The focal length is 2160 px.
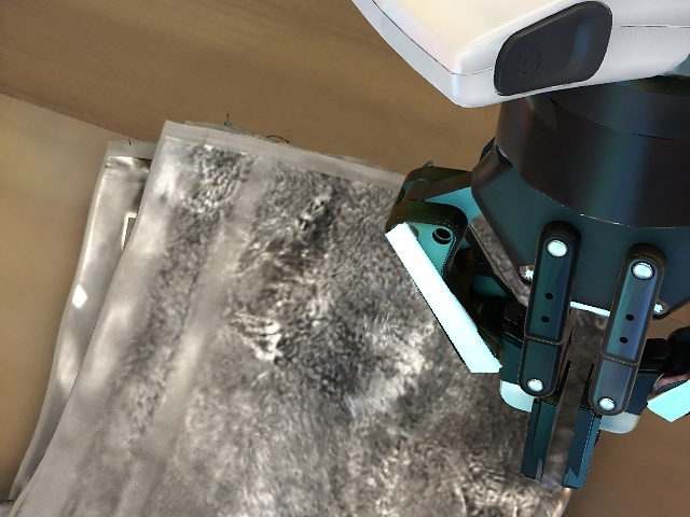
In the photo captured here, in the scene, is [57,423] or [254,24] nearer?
[57,423]

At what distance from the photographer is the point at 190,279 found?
2.325 feet

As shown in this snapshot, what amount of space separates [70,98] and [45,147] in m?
0.137

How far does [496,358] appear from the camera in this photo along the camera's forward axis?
656 millimetres

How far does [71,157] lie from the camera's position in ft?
2.405

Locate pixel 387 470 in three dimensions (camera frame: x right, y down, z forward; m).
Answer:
(0.014, 0.070, 0.708)

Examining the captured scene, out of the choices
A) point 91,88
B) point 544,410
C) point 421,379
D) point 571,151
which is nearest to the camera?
point 571,151

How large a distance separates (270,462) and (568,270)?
13.0 centimetres

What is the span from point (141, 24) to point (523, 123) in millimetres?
320

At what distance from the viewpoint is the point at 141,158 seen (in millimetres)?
732

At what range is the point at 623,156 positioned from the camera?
56.8 cm

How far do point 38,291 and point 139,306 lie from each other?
40 millimetres

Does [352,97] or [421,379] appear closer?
[421,379]

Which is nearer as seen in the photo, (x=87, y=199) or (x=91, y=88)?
(x=87, y=199)

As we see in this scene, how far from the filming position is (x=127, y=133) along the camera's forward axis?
2.842ft

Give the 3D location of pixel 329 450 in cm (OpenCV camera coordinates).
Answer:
(-0.5, 6.3, 70.3)

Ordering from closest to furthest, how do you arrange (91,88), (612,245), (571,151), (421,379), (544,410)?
(571,151) → (612,245) → (544,410) → (421,379) → (91,88)

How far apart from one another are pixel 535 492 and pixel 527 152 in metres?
0.149

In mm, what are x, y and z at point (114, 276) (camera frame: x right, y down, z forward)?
(-76, 6, 710)

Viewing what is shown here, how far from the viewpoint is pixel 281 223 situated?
71.4 centimetres

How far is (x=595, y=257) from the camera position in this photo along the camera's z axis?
0.624 m

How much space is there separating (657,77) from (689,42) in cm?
2.8

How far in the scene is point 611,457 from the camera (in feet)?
2.375
